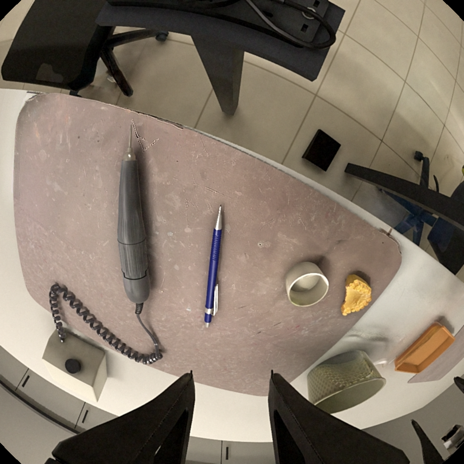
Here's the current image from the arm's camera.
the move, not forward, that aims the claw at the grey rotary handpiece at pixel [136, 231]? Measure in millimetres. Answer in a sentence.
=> The in-plane displacement between the gripper axis and the grey rotary handpiece at pixel [136, 231] amounts to 87 mm left and 67 mm up.
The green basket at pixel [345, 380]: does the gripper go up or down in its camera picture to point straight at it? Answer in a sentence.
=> In image space, the end effector points at the green basket after moving down.
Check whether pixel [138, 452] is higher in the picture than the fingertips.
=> No.
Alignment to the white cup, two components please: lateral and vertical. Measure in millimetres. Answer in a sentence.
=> The in-plane displacement between the gripper axis and the white cup amounts to 83 mm right and 1 mm up.
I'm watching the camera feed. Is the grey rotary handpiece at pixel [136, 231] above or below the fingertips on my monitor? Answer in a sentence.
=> The grey rotary handpiece at pixel [136, 231] appears above the fingertips in the shot.
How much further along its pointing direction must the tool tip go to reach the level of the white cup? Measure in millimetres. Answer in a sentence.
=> The along-axis distance from the fingertips to the white cup works out to 145 mm.
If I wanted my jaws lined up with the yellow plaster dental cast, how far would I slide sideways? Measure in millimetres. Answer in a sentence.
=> Measured left/right from the fingertips, the yellow plaster dental cast sits 149 mm right.
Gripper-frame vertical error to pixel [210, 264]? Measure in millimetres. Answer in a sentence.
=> In the gripper's frame, pixel [210, 264] sits relative to its pointing line, up or down, at 31 mm up.
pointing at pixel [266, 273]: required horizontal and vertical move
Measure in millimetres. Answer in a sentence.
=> Before approaching pixel [266, 273], the arm must first move 37 mm right and 18 mm up.
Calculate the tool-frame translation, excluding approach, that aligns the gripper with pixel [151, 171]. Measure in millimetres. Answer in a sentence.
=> The horizontal and vertical correction to target pixel [151, 171] is 74 mm left and 122 mm up.
